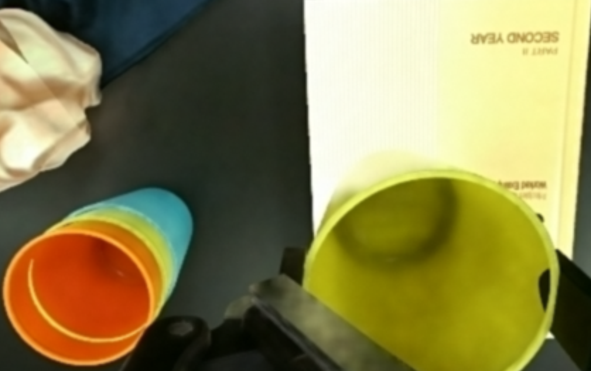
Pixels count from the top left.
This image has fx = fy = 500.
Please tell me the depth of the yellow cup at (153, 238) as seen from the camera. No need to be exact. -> About 30 cm.
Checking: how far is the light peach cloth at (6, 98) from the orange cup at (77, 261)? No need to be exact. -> Just about 11 cm.
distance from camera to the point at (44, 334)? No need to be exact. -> Approximately 30 cm.
